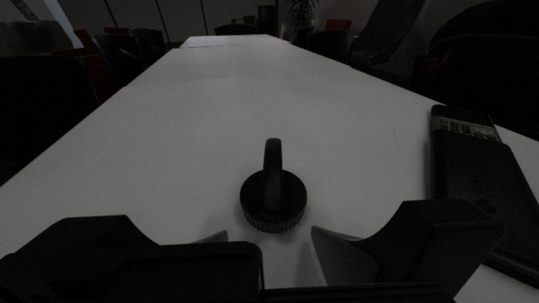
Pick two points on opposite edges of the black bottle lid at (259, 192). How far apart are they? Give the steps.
True size ≈ 6.8 cm
Edges: (240, 203), (295, 175)
Size in the image = √((295 − 240)² + (203 − 175)²) = 62 px
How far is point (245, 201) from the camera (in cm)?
17.1
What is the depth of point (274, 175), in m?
0.14
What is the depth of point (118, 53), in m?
1.14
